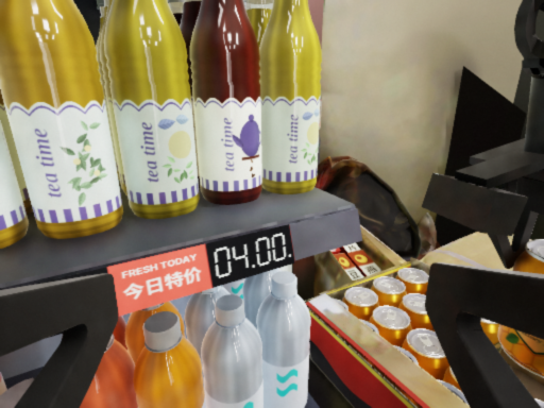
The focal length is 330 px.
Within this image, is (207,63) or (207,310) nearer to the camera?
(207,63)

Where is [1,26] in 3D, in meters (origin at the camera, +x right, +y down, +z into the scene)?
(-0.156, -0.102, 0.188)

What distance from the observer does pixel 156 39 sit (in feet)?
0.748

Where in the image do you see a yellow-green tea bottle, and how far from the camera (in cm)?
[151, 156], 25.0 cm

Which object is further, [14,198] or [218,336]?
[218,336]

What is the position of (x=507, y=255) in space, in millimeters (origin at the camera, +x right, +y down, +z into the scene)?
(192, 42, 266)

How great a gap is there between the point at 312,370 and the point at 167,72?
552 millimetres

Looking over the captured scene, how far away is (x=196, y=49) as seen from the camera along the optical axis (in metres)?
0.263

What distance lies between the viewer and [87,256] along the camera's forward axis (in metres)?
0.210

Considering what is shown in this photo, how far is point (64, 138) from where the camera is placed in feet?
0.699

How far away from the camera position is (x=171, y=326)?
29.2 cm

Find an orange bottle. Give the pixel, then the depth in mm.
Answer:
(162,358), 291 mm

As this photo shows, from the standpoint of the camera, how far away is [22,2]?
7.43 inches

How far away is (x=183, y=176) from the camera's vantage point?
0.876 ft

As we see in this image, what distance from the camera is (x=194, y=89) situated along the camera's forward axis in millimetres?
279

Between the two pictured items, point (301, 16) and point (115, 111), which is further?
point (301, 16)

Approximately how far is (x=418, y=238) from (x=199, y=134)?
3.672ft

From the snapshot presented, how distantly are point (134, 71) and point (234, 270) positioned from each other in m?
0.158

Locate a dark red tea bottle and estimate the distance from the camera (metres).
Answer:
[225, 111], 0.271 metres

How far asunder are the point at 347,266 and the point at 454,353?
68.7cm
